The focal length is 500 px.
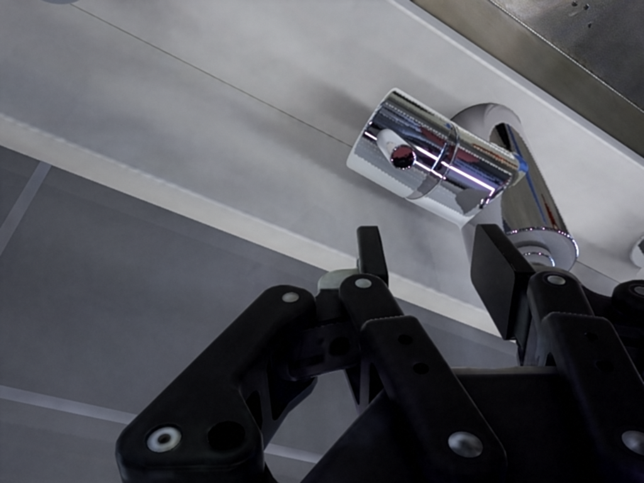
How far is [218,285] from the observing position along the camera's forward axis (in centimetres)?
22.3

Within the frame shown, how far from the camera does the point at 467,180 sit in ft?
0.829

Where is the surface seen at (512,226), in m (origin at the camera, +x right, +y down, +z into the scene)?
(0.092, -0.007, 0.242)

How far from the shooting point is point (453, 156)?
24.8 cm

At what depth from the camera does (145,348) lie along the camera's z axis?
188mm

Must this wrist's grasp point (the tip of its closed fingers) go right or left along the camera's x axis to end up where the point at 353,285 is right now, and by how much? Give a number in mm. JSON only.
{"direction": "left", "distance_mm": 27}

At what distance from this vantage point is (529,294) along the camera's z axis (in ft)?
0.409

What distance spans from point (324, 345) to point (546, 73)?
1.086 feet

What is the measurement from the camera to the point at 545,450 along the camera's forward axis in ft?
0.264

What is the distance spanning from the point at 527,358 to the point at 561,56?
0.417m

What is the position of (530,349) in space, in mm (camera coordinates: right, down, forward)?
(49, 26, 118)

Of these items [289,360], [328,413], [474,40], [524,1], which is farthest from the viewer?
[524,1]

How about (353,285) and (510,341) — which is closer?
(353,285)

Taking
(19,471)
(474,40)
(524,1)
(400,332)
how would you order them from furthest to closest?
(524,1)
(474,40)
(19,471)
(400,332)

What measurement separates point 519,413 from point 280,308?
5.5 centimetres

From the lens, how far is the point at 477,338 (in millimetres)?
302

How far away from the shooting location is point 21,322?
0.557 ft

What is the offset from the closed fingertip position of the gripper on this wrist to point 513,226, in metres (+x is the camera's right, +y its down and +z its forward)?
(0.057, -0.010, 0.069)

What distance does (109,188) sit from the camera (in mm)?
223

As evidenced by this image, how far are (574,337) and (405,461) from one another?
0.043 m

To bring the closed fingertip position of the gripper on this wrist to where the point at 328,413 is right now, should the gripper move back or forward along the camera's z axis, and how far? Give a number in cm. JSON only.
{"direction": "forward", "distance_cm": 4.1}

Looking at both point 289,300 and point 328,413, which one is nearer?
point 289,300

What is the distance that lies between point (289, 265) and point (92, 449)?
0.124 m

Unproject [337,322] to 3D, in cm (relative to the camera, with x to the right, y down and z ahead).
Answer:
(0.4, 2.0, 12.1)

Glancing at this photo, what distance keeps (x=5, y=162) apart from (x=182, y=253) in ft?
0.258

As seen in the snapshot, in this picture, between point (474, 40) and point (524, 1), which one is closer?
point (474, 40)

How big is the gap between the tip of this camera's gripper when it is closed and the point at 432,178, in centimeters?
8.8
